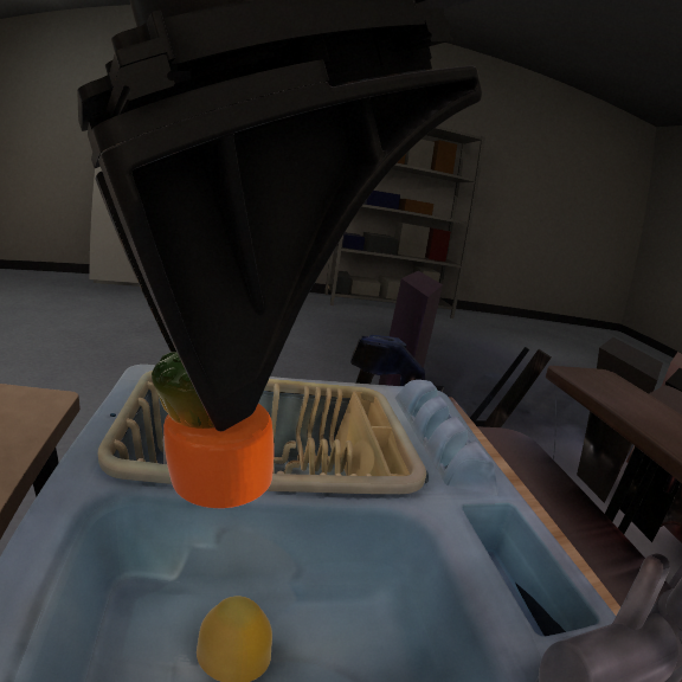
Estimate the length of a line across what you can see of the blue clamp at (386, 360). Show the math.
True size ≈ 8.2 cm
Endpoints: (350, 359), (417, 361)
Size in pixels = √((417 − 350)² + (361 − 359)²) = 67 px
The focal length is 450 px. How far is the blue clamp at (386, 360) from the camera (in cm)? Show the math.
Depth = focal length × true size ÷ size in pixels = 450 × 8.2 ÷ 67 = 55.1 cm
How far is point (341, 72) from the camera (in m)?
0.103
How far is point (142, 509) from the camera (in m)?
0.199
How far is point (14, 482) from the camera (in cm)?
33.8
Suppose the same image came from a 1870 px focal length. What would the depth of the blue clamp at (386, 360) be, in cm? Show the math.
Depth = focal length × true size ÷ size in pixels = 1870 × 8.2 ÷ 67 = 228.9 cm
